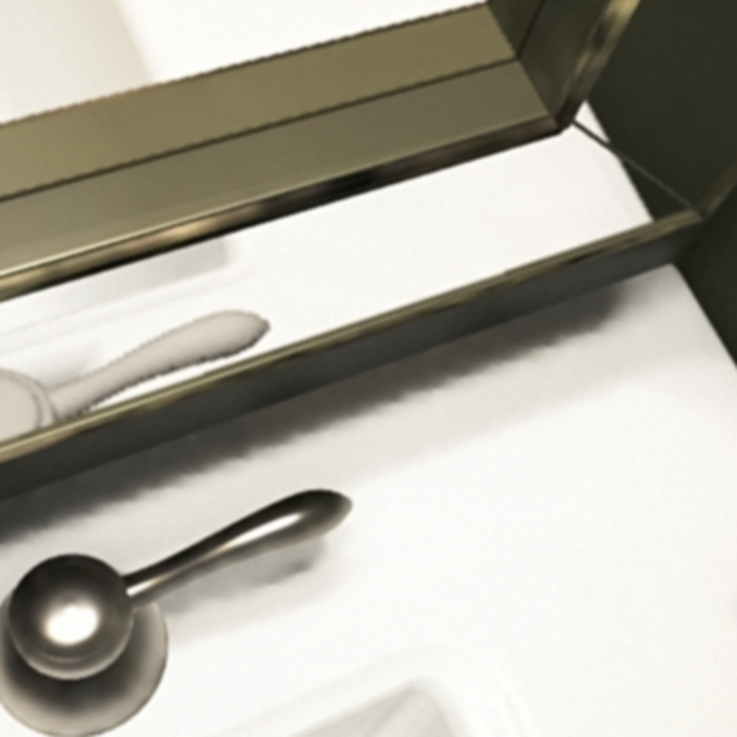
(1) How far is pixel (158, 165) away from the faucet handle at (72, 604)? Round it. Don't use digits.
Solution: Six inches
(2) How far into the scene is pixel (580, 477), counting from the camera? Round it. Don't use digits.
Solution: Eighteen inches
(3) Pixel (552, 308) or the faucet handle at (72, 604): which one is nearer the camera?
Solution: The faucet handle at (72, 604)
